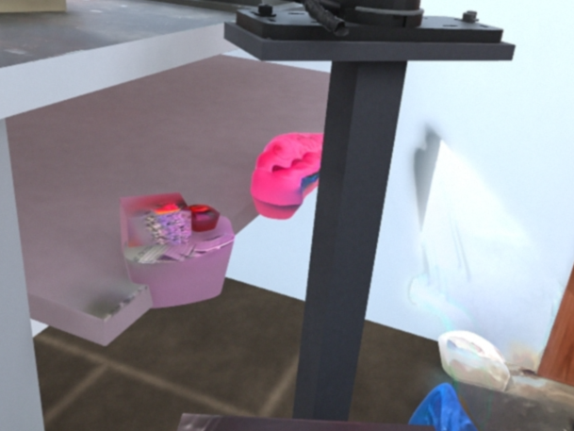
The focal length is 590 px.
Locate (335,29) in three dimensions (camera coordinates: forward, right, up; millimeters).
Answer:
(369, 30, 117)

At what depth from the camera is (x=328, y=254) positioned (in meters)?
0.507

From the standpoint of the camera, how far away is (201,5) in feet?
2.087

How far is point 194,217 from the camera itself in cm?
47.2

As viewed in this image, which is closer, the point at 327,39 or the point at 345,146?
the point at 327,39

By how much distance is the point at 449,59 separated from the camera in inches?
17.11

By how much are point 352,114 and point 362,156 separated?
0.121 feet

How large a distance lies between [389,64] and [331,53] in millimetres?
64

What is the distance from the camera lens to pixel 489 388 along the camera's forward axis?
4.076ft

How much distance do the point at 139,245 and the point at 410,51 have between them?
0.251 meters

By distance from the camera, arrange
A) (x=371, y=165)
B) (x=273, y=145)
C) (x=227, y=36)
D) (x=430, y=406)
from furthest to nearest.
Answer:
1. (x=430, y=406)
2. (x=273, y=145)
3. (x=371, y=165)
4. (x=227, y=36)

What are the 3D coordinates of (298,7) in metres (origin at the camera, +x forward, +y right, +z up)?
(0.665, 0.013, 0.236)

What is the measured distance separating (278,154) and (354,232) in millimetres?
161

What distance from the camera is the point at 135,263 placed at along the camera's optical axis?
44.7 centimetres

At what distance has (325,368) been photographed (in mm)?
553

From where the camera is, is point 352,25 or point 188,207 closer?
point 352,25

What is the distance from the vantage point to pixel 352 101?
44.3 centimetres

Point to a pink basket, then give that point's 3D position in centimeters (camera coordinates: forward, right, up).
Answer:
(171, 270), at (46.2, -9.1, -4.3)
